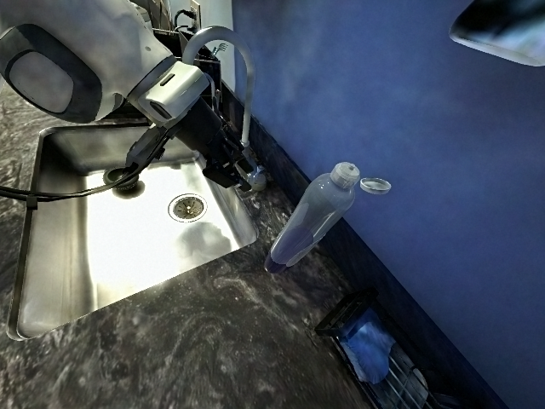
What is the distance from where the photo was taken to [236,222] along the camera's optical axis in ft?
1.77

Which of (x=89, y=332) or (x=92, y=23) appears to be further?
(x=89, y=332)

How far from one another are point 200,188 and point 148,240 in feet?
0.77

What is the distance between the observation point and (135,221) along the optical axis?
0.51 metres

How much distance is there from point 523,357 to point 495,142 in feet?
0.84

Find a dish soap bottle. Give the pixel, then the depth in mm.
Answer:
(308, 213), 211 mm

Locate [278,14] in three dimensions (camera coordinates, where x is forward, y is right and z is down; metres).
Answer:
(0.360, 0.013, -0.396)

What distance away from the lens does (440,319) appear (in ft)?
0.88

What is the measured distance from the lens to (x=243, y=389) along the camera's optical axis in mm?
250

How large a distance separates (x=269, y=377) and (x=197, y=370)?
109 millimetres

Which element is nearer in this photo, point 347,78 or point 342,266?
point 347,78

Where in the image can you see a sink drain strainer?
(195, 207)

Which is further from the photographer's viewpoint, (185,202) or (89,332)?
(185,202)

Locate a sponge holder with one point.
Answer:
(354, 317)

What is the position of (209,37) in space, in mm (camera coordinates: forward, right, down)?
(286, -105, -277)

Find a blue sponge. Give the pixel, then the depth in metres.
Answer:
(370, 351), 0.253 metres

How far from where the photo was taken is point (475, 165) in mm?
193

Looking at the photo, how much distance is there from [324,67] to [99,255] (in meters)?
0.66

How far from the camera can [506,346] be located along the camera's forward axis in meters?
0.21

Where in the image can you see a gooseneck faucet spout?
(212, 35)

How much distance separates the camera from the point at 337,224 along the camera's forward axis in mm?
371

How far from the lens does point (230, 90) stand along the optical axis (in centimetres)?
62.4
